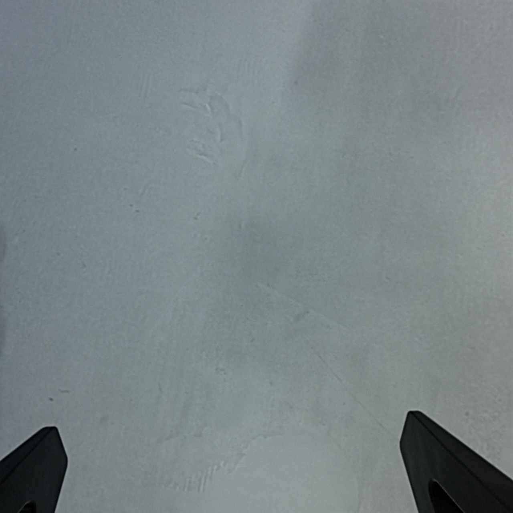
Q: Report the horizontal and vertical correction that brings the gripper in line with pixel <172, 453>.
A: left: 3.9 centimeters / down: 10.8 centimeters
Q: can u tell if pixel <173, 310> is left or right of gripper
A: left
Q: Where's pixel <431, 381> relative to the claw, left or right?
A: right
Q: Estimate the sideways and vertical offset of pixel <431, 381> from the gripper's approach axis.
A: right: 10.2 centimeters / down: 6.1 centimeters
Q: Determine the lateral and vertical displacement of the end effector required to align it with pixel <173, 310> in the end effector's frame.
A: left: 3.9 centimeters / down: 4.3 centimeters
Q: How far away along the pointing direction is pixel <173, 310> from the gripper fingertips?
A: ~12.1 centimeters
